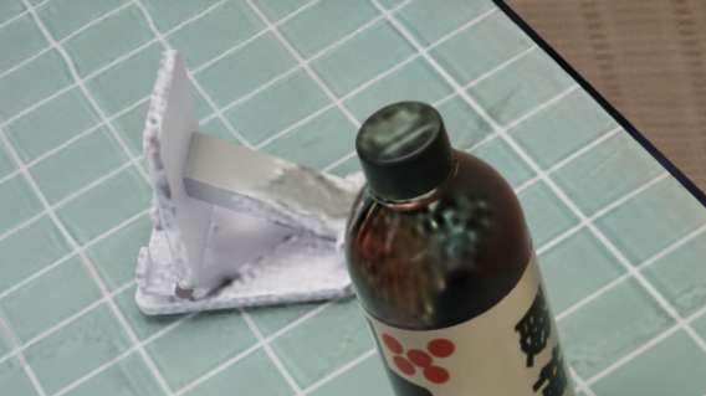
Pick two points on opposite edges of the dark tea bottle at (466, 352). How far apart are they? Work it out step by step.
Real span ≈ 6.2 cm
Edges: (388, 379), (556, 323)
Span in pixels = √((556 − 388)² + (379 − 323)²) = 177 px
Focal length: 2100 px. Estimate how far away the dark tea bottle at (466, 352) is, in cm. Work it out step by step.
Depth = focal length × real span ÷ span in pixels = 2100 × 6.2 ÷ 177 = 73.6 cm
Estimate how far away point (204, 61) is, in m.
1.029
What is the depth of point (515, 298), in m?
0.700
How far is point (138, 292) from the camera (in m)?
0.919
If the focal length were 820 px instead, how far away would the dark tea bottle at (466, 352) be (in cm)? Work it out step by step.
Depth = focal length × real span ÷ span in pixels = 820 × 6.2 ÷ 177 = 28.7 cm
